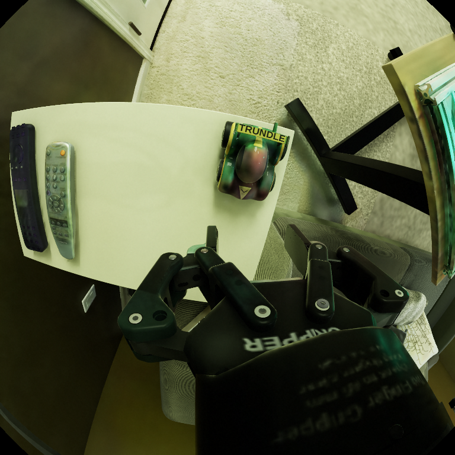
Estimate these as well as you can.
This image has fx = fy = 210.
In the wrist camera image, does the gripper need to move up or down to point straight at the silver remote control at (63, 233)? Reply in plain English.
I'd say down.
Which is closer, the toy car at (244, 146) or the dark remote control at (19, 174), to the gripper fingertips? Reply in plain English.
My pick is the toy car.
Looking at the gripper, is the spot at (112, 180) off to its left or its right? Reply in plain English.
Left, as far as I can tell.
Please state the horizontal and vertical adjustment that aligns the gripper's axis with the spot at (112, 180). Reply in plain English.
It's 6.1 inches left and 1.4 inches up.
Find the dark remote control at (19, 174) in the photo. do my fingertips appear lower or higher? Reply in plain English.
In the photo, the fingertips appear lower than the dark remote control at (19, 174).
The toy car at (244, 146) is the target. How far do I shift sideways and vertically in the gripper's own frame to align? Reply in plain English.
Shift 0.1 inches left and 2.7 inches up.
